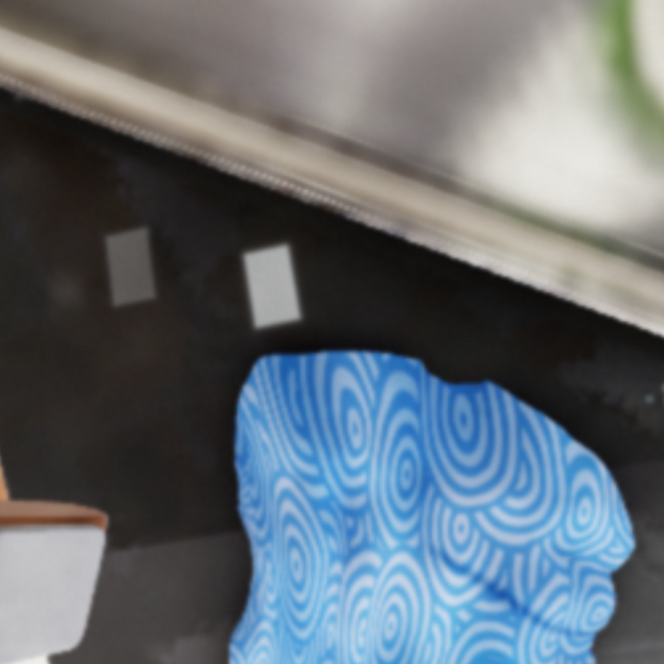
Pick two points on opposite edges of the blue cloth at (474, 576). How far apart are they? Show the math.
Real span ≈ 10.9 cm
Endpoints: (253, 571), (610, 580)
Span in pixels = √((610 − 253)² + (580 − 571)²) = 357 px
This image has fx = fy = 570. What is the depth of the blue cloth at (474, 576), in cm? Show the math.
Depth = focal length × real span ÷ span in pixels = 570 × 10.9 ÷ 357 = 17.4 cm
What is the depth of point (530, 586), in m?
0.16
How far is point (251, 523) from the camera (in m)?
0.18
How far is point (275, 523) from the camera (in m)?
0.17
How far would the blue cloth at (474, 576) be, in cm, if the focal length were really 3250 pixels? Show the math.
Depth = focal length × real span ÷ span in pixels = 3250 × 10.9 ÷ 357 = 99.2 cm
